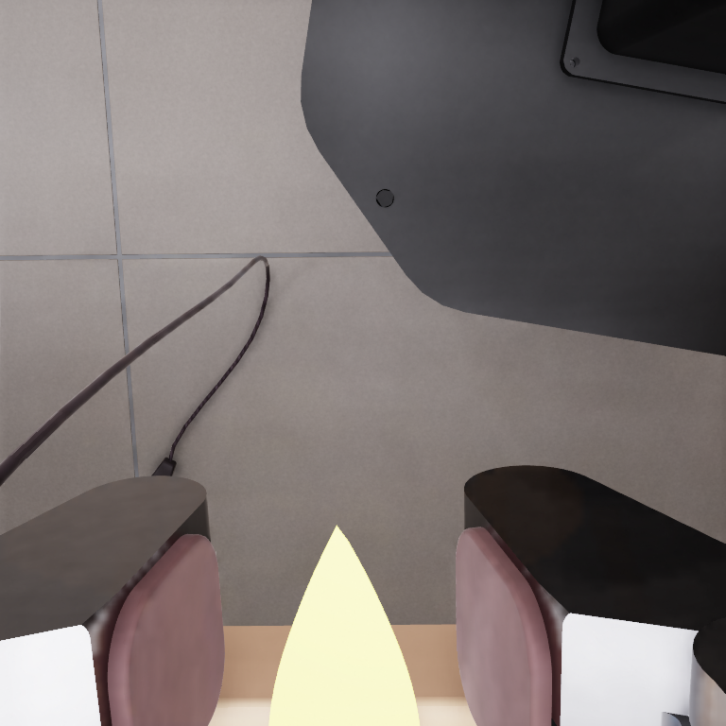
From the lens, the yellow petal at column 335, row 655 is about 137 mm away.
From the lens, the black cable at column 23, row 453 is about 234 mm away.
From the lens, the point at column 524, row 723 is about 102 mm away.
